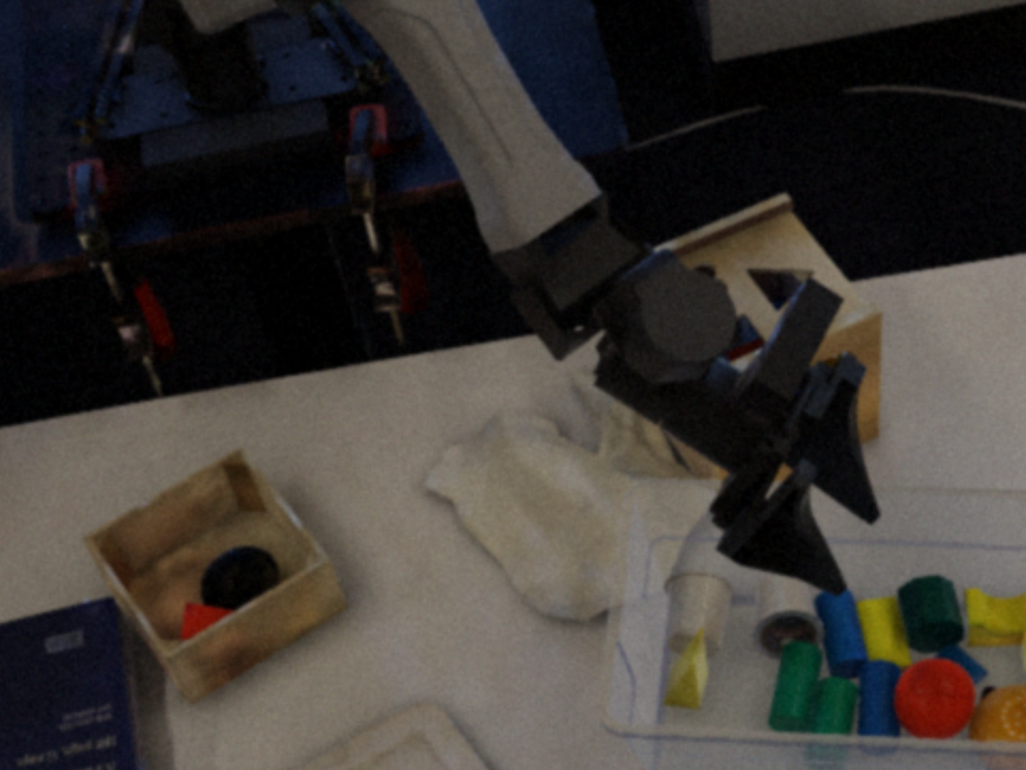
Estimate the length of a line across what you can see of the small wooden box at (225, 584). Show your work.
True size ≈ 14.7 cm
Edges: (166, 488), (270, 656)
Size in pixels = √((270 − 166)² + (656 − 488)²) = 198 px
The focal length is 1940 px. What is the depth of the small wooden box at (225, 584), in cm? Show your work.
Distance from the camera = focal length × true size ÷ size in pixels = 1940 × 14.7 ÷ 198 = 144.0 cm
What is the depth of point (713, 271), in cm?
145.9
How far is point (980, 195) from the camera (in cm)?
268.6
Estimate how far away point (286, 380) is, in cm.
155.6
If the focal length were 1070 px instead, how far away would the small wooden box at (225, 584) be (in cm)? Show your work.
Distance from the camera = focal length × true size ÷ size in pixels = 1070 × 14.7 ÷ 198 = 79.4 cm
